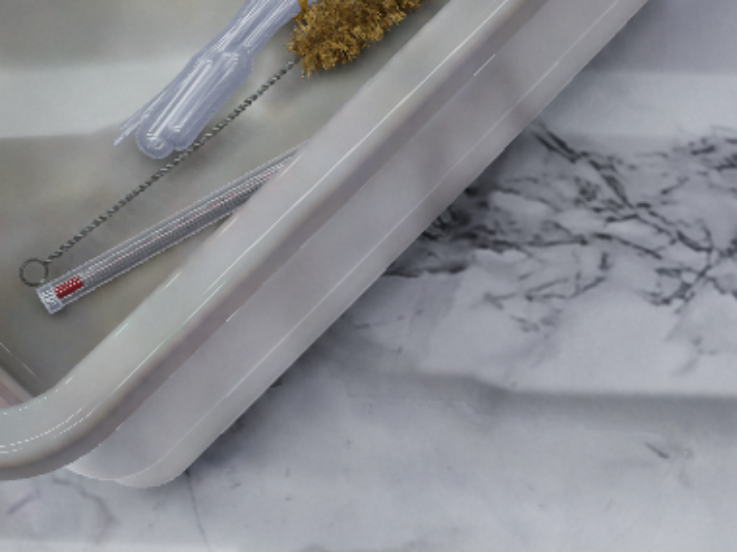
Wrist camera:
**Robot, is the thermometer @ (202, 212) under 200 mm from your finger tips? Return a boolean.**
false

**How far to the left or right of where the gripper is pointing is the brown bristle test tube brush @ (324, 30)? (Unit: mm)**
left 32

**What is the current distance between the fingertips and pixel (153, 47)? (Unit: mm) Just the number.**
398

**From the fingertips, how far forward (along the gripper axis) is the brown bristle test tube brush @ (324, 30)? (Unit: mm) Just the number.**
350

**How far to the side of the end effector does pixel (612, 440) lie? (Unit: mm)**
right 57

